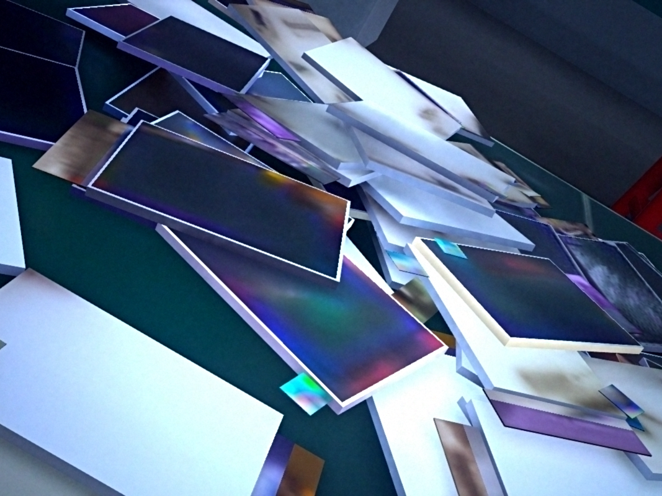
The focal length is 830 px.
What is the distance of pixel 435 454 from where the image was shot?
184mm

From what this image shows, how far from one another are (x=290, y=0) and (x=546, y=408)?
242 mm

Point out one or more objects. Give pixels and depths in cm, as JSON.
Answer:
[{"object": "display panel", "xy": [522, 380], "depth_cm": 20.1}, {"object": "white panel", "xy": [137, 443], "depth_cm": 14.8}, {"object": "dark panel", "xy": [293, 209], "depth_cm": 22.2}]

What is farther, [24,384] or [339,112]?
[339,112]

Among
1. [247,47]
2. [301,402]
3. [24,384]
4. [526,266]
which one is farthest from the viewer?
[247,47]

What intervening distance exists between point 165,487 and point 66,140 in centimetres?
10.2

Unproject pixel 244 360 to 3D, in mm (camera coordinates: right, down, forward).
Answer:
(-20, 26, 191)

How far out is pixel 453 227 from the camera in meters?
0.25

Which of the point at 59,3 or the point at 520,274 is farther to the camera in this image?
the point at 59,3

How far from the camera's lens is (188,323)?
7.56 inches

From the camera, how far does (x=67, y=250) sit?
0.630 ft

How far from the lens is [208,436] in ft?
0.52

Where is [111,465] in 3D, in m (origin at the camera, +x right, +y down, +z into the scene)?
(-0.037, 0.037, 0.141)

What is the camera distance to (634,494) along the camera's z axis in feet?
0.65

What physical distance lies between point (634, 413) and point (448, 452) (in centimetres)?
6.5

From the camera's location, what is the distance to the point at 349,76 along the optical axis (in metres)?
0.33

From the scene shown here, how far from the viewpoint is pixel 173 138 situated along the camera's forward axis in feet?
0.76

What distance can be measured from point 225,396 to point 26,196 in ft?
0.24
